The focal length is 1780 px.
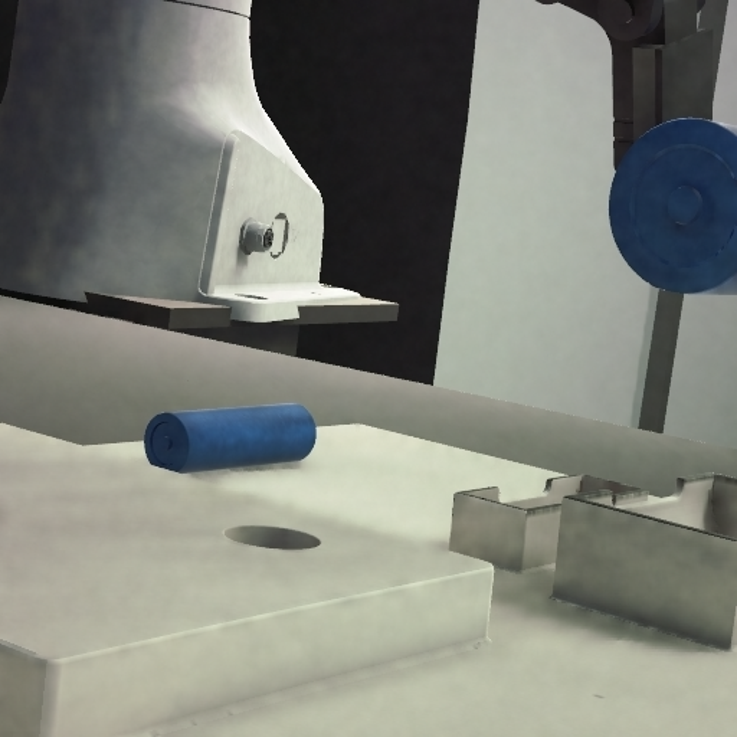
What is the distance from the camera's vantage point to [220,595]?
26.3cm

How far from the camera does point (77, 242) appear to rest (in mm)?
808

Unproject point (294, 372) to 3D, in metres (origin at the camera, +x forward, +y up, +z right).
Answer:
(0.679, -0.001, -0.028)

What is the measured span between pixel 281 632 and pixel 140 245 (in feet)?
1.860

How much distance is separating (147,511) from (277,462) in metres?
0.136

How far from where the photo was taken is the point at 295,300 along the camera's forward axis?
2.845 feet

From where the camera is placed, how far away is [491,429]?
59.8 centimetres

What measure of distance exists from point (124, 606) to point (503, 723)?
59 mm

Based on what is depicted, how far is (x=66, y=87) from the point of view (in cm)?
81.1

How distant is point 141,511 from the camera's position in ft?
1.021

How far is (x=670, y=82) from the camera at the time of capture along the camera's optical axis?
0.356 metres

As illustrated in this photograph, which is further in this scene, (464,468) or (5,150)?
(5,150)

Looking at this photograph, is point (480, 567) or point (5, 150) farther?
point (5, 150)

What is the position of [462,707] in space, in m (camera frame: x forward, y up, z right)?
(0.269, -0.051, 0.014)

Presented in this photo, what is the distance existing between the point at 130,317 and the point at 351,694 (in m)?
0.539

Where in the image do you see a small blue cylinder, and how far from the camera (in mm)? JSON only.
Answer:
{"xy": [197, 433], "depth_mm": 415}

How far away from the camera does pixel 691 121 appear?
0.333m
